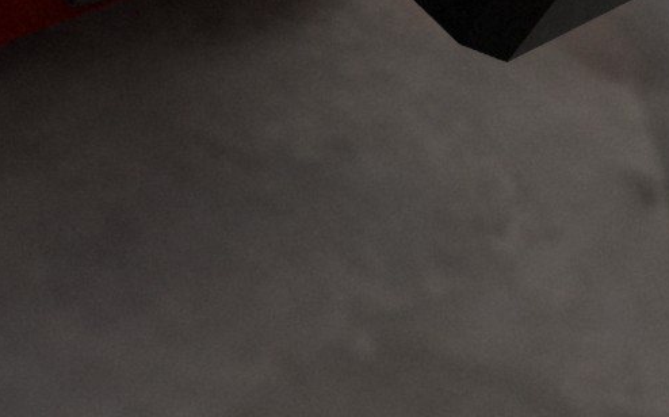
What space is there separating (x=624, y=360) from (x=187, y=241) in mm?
96

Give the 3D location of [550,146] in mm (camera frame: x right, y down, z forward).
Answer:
(54, -15, 266)

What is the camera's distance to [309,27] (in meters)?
0.283

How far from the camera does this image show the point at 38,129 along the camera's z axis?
0.804 ft

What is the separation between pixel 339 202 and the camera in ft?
0.800

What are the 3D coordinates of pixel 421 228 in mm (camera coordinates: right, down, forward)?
(20, 4, 242)

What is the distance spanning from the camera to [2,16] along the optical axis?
8.78 inches

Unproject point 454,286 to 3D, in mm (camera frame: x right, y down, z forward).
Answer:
(26, 17, 233)

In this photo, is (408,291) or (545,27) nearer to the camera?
(545,27)

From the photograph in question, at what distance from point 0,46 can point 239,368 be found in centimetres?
10.4

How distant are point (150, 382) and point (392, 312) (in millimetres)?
51

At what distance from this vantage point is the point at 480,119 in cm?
26.9

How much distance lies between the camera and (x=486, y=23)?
5.58 inches

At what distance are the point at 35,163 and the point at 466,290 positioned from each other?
0.097 m

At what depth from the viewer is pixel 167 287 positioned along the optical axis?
0.729ft

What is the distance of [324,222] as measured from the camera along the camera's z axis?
23.9 centimetres

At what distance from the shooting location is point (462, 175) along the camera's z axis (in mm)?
255

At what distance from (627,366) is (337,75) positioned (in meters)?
0.102

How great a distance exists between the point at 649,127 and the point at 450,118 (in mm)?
55
